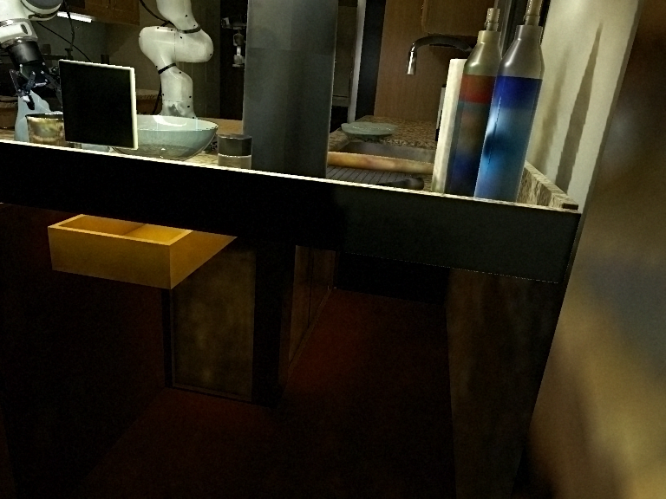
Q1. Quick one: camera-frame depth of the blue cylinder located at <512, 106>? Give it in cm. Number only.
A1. 71.4

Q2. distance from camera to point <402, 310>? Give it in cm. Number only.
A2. 235.7

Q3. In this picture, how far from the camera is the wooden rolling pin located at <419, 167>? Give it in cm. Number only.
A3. 129.7

